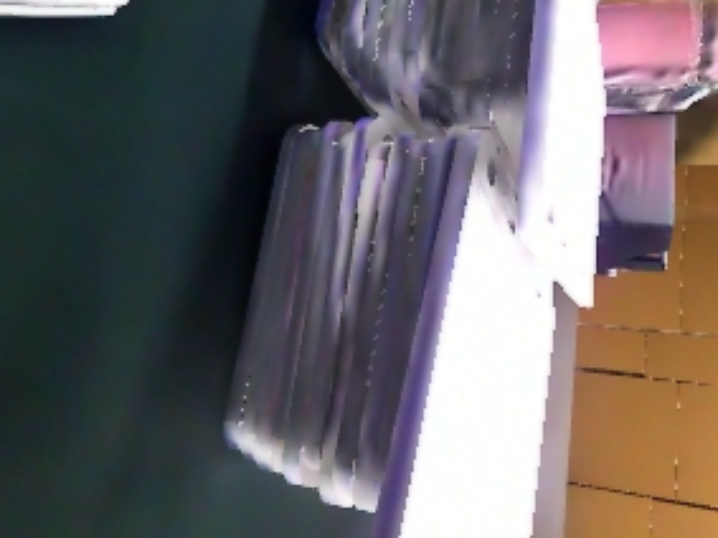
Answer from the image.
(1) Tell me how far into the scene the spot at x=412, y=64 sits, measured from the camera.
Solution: 6.4 inches
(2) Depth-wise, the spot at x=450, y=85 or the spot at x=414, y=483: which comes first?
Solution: The spot at x=414, y=483
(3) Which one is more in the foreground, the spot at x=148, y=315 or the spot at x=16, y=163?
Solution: The spot at x=16, y=163
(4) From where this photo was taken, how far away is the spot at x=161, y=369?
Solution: 5.9 inches
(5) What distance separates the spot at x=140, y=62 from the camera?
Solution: 5.4 inches
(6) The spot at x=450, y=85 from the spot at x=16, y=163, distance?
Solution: 4.1 inches
